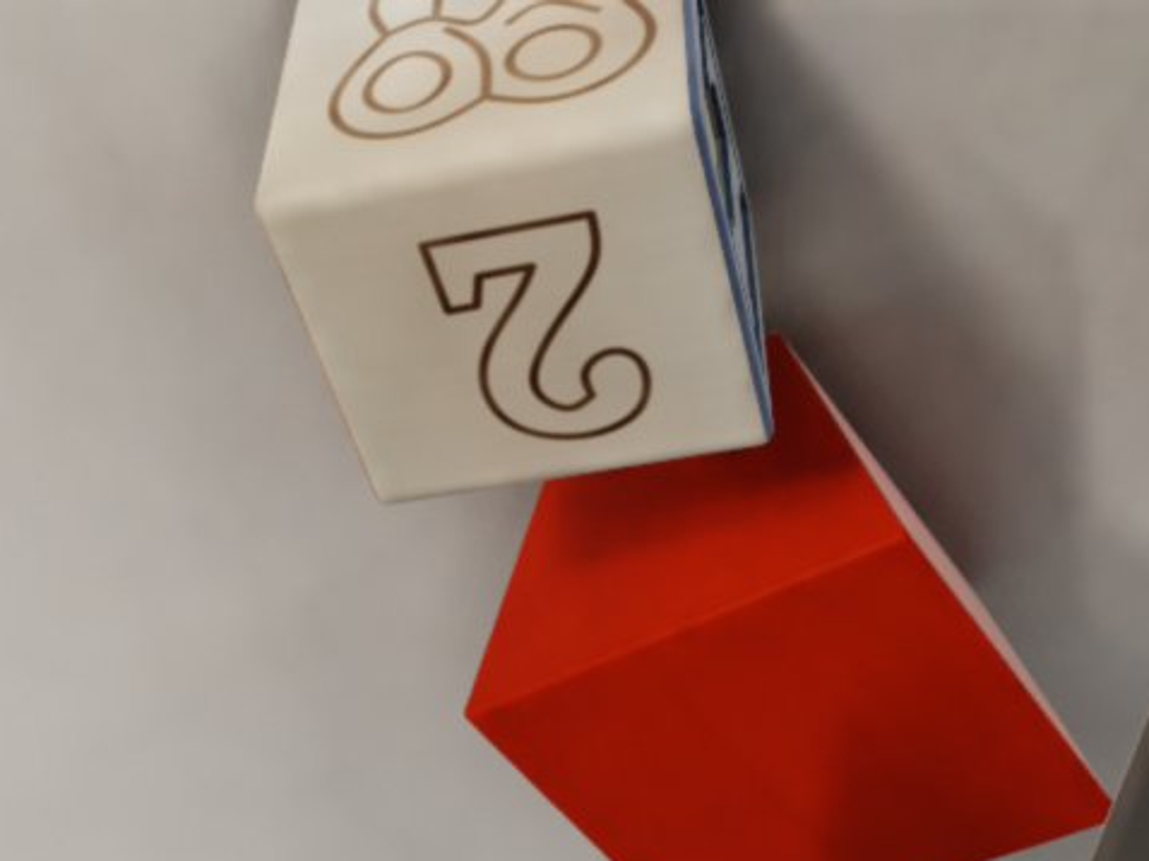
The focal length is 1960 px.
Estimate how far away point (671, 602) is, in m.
0.158
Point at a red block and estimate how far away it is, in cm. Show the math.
Location: (777, 778)
Endpoints: (569, 821), (953, 565)
Apparent span = √((953 − 569)² + (821 − 565)²) = 462 px
Actual span ≈ 4.1 cm
Distance from the camera = focal length × actual span ÷ apparent span = 1960 × 4.1 ÷ 462 = 17.4 cm
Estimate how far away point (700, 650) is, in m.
0.157
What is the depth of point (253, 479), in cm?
19.4
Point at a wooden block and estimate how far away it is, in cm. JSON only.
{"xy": [549, 251], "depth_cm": 13.4}
